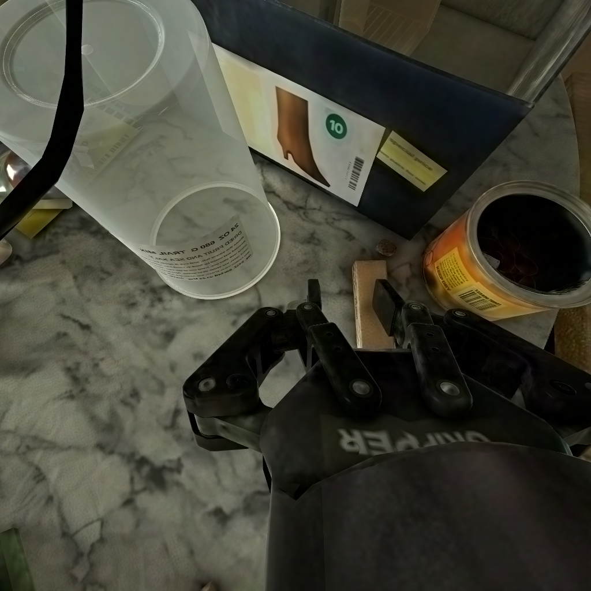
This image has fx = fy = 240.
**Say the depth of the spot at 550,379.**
The spot at 550,379 sits about 7.7 cm away.

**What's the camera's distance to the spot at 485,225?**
Maybe 19.7 cm.

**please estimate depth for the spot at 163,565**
Close to 15.8 cm.

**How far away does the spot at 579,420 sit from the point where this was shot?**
Roughly 7.3 cm.

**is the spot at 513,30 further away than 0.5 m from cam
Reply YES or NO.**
NO

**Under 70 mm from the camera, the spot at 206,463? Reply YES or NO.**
NO

